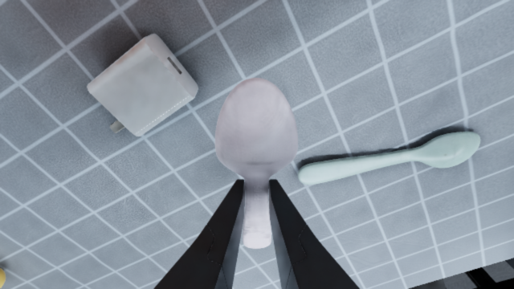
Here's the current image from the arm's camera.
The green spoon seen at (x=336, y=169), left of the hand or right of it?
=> right
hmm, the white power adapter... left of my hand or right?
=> left
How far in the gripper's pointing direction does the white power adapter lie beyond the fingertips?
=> 2.2 inches
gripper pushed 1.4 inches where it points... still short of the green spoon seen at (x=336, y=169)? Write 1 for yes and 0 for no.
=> 1
